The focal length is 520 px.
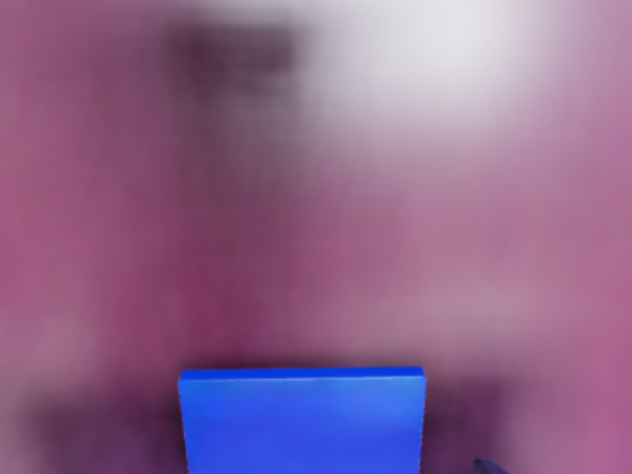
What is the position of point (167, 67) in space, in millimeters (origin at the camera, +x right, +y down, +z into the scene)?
(-24, -27, 83)

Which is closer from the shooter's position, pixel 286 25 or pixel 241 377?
pixel 286 25

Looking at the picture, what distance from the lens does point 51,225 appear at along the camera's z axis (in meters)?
0.092

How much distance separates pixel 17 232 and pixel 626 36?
0.107m

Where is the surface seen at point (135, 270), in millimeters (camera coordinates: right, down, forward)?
(-33, 6, 96)

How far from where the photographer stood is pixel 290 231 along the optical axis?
0.094m

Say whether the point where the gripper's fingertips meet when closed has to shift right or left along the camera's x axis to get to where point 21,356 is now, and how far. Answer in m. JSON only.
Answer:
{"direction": "left", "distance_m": 0.056}

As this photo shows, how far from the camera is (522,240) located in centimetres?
9.6

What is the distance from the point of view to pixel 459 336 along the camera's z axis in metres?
0.103

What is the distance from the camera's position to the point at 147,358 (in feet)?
0.338

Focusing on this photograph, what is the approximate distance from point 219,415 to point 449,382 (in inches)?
1.85

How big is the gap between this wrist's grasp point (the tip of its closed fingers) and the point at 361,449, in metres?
0.013

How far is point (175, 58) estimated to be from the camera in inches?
3.26

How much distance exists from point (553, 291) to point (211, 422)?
0.072 meters

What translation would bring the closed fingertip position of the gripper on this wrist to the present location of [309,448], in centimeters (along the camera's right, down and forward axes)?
(0.0, -0.8, 0.3)

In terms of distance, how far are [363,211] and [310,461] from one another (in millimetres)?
54

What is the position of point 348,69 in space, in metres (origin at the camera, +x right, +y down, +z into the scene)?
(0.005, -0.027, 0.084)

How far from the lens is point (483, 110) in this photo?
0.087 metres

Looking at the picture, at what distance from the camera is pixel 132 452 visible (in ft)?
0.366

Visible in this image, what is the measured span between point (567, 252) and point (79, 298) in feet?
0.299

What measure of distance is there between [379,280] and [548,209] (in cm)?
3.3

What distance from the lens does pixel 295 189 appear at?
9.1 centimetres
